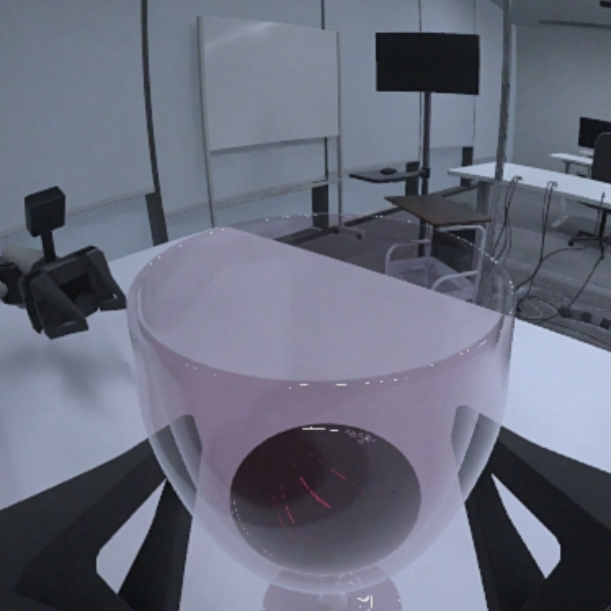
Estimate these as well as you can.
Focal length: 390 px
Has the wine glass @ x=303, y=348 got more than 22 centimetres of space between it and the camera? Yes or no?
No.

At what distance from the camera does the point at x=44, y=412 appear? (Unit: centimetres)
41 centimetres.

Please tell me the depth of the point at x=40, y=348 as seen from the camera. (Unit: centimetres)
54 centimetres.

